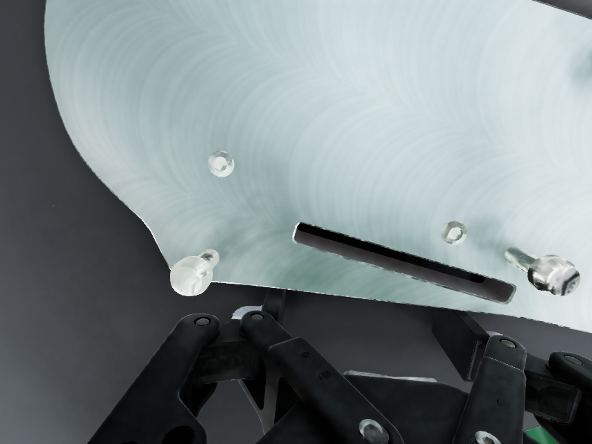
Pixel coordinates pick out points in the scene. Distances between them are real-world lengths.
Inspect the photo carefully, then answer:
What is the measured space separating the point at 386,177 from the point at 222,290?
10.3 centimetres

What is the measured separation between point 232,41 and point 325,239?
0.092 metres

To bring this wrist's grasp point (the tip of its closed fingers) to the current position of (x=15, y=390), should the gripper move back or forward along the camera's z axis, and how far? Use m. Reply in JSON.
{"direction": "forward", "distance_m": 0.022}

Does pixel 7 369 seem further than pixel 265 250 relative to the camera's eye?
Yes

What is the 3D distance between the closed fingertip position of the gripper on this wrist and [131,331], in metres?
0.128

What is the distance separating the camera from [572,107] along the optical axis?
0.355ft

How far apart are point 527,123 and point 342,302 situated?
0.114 metres

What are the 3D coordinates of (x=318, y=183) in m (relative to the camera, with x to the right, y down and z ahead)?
(0.010, -0.016, 0.122)

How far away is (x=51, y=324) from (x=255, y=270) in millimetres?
132

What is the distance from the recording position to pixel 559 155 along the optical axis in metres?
0.112

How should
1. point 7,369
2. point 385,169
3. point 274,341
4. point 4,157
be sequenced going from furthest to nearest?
point 7,369 → point 4,157 → point 385,169 → point 274,341

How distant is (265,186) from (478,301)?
0.107 meters

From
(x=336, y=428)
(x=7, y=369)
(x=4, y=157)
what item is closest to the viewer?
(x=336, y=428)

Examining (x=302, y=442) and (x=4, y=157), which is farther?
(x=4, y=157)

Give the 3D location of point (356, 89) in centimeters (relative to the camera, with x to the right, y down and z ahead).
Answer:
(2.4, -5.1, 11.3)

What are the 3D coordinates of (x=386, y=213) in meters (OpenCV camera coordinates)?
(0.038, -0.004, 0.123)

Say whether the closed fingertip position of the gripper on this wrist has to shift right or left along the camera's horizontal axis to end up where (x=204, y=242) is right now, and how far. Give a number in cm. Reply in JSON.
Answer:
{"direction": "left", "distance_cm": 7.4}

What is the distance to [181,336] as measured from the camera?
0.096 meters

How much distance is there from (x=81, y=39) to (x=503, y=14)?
0.516ft

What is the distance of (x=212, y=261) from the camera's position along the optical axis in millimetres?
124

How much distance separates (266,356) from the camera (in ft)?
0.301

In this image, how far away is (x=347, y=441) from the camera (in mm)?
62

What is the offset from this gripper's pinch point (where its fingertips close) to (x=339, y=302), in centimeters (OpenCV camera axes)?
(-1.0, 0.2, -0.7)

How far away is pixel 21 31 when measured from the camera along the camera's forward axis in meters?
0.139

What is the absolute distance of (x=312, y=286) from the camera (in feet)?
0.436

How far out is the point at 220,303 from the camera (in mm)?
163
